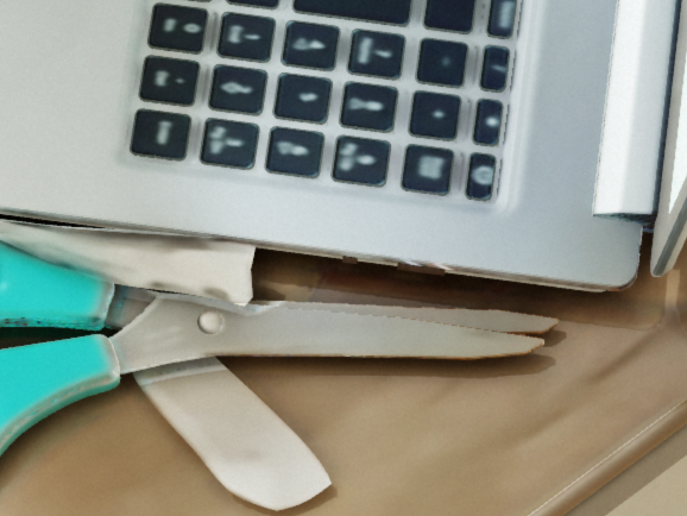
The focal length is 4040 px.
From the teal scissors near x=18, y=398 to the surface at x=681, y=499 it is 0.835 m.
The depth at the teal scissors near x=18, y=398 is 1.077 m.
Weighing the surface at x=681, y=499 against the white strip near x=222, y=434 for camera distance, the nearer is the white strip near x=222, y=434.
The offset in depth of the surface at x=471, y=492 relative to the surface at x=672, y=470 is -0.796 m.
